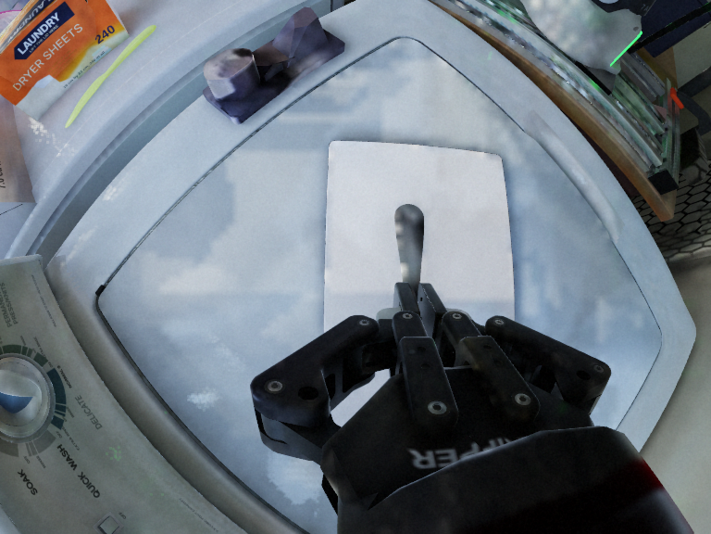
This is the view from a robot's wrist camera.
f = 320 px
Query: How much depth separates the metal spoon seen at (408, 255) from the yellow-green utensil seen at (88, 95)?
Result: The gap is 76 millimeters.
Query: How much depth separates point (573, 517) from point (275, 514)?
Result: The gap is 198 millimeters.
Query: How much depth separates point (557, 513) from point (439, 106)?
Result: The gap is 245 millimeters.
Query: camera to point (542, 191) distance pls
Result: 269 millimeters from the camera.
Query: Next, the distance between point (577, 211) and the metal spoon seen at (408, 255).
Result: I'd say 229 millimeters.
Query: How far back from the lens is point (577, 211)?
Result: That's 272 millimeters.
